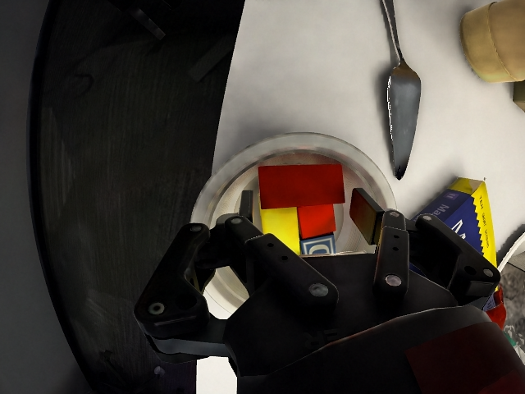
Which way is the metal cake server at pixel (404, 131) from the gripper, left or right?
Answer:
Right
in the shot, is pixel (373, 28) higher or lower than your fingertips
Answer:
Higher
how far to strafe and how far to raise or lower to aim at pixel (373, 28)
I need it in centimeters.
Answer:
Right 8.1 cm, up 13.9 cm
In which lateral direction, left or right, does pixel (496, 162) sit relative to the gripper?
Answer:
Right
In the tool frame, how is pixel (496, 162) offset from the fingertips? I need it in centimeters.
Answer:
Right 28.2 cm, up 1.8 cm, forward 6.3 cm
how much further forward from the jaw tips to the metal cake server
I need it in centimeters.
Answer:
Approx. 5.6 cm
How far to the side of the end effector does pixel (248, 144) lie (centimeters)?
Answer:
Left 3.7 cm
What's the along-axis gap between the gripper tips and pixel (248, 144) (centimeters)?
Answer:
Approx. 5.9 cm
